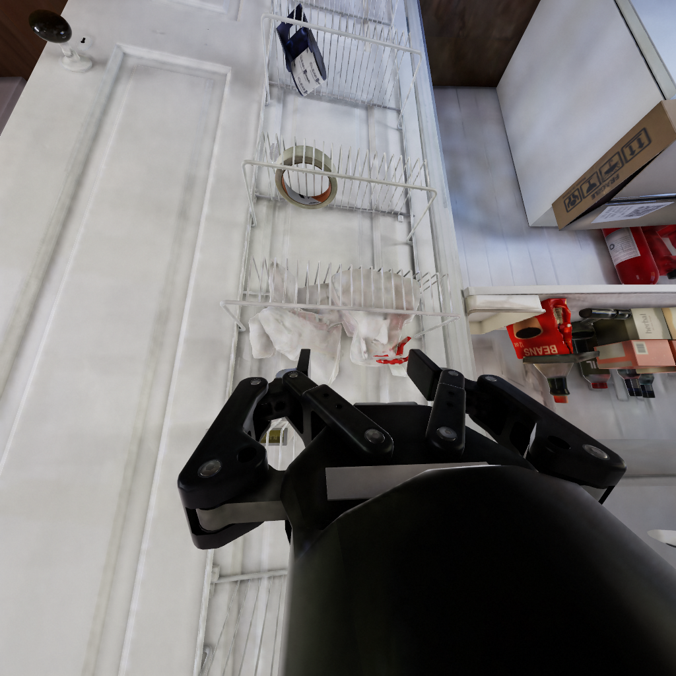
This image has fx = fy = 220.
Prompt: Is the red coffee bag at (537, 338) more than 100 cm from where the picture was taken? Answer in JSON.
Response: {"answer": false}

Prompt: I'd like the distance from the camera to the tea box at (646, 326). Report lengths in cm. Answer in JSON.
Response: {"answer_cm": 55.5}

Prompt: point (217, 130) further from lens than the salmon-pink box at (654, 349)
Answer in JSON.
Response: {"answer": false}

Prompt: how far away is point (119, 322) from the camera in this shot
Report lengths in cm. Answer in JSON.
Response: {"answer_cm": 32.2}

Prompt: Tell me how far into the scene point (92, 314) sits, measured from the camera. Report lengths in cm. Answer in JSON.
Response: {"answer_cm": 31.9}

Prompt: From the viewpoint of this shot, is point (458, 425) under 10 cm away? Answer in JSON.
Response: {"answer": true}

